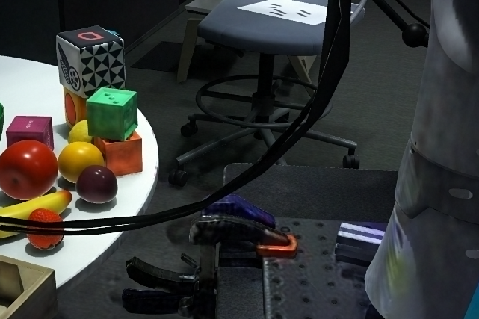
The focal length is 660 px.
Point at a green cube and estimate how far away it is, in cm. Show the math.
Location: (112, 110)
Edge pixels: (86, 114), (137, 114)
Span in pixels = 137 - 86 = 51 px
Actual span ≈ 7.5 cm
Distance from the camera = focal length * actual span / span in pixels = 660 * 7.5 / 51 = 97.1 cm
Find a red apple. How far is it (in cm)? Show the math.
Location: (32, 176)
Edge pixels: (4, 192), (49, 147)
Span in pixels = sqrt((49 - 4)^2 + (192 - 147)^2) = 64 px
Actual span ≈ 8.0 cm
Distance from the camera = focal length * actual span / span in pixels = 660 * 8.0 / 64 = 82.5 cm
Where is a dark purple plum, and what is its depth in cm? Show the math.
Location: (101, 190)
Edge pixels: (76, 184), (117, 184)
Span in pixels = 117 - 76 = 41 px
Actual span ≈ 5.2 cm
Distance from the camera = focal length * actual span / span in pixels = 660 * 5.2 / 41 = 83.7 cm
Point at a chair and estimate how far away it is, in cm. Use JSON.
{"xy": [225, 25], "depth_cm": 219.4}
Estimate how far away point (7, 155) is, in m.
0.838
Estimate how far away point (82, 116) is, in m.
1.013
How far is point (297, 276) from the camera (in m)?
0.634
